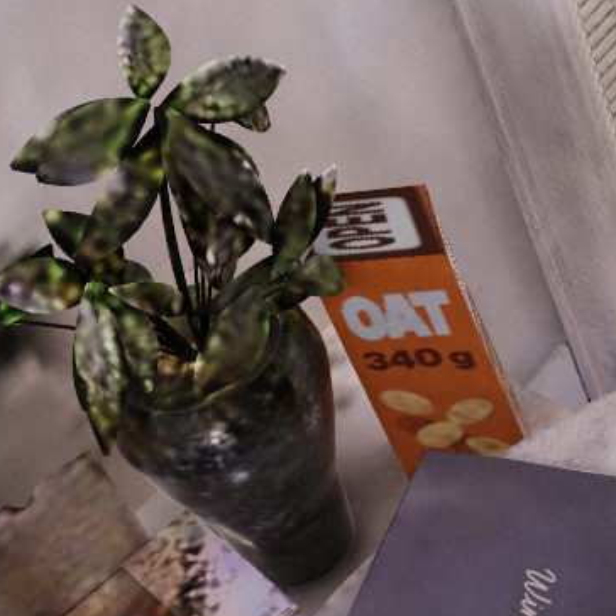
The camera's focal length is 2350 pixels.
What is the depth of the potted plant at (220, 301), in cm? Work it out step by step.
Physical span ≈ 25.4 cm
Endpoints: (104, 455), (313, 181)
Span in the image = √((313 - 104)² + (455 - 181)²) = 345 px
Distance from the camera = focal length · physical span / span in the image = 2350 · 25.4 / 345 = 173.0 cm
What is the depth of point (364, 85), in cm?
235.8
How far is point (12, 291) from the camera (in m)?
1.70
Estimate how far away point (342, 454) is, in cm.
204.3
